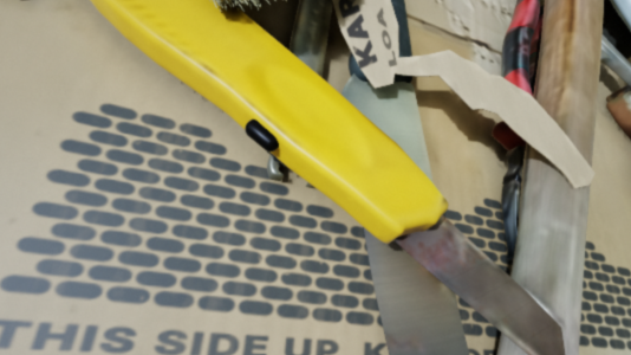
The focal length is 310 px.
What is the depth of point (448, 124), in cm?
16.7
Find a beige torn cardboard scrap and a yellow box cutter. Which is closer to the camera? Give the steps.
Beige torn cardboard scrap: pixel (489, 94), depth ≈ 13.8 cm
Yellow box cutter: pixel (285, 111), depth ≈ 10.5 cm
Depths: 10.5 < 13.8
Closer to the camera: yellow box cutter
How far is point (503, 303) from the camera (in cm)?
10.7
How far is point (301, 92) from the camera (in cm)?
10.9
